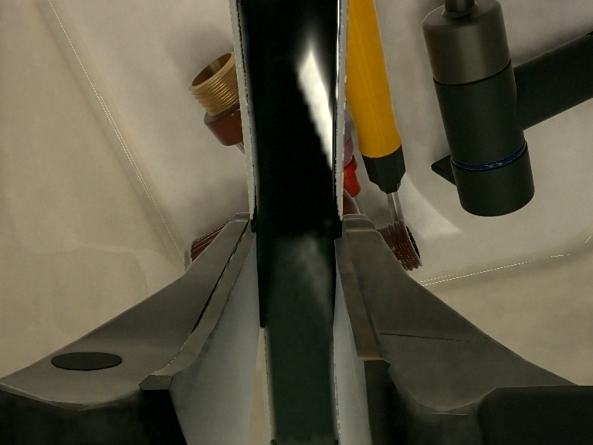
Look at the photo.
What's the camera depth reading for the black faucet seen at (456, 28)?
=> 19.1 centimetres
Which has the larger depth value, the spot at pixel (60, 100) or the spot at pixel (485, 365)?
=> the spot at pixel (60, 100)
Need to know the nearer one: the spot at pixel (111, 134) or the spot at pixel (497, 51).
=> the spot at pixel (497, 51)
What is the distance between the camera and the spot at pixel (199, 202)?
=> 27.2 centimetres
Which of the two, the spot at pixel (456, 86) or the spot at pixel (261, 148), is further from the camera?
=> the spot at pixel (456, 86)
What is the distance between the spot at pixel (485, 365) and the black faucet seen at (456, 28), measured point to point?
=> 14.1 centimetres
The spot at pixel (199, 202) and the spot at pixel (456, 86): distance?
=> 11.7 centimetres
